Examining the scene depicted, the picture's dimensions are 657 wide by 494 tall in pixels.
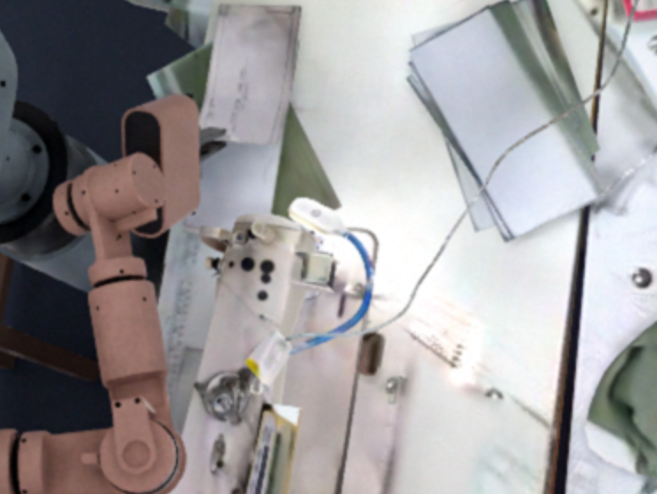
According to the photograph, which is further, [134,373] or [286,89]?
[286,89]

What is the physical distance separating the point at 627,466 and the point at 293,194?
55.1 centimetres

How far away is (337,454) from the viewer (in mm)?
1564

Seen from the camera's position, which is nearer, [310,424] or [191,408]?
[191,408]

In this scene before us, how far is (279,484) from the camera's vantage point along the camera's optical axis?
1279mm

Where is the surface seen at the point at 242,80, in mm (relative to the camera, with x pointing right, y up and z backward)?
(-118, 228, -1698)

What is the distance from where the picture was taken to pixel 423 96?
163.5cm

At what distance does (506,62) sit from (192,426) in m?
0.628

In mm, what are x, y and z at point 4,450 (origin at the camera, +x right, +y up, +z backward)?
(-294, -185, -1126)

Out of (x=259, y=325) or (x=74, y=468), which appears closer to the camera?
(x=74, y=468)

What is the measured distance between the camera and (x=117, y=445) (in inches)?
42.98

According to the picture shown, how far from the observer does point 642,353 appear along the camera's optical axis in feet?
4.891

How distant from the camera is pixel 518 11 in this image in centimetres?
163.2

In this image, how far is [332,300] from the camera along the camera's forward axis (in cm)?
160.9

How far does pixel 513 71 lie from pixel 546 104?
0.063 metres

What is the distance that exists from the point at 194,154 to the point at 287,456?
38.1 centimetres

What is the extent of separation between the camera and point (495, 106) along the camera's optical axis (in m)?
1.604
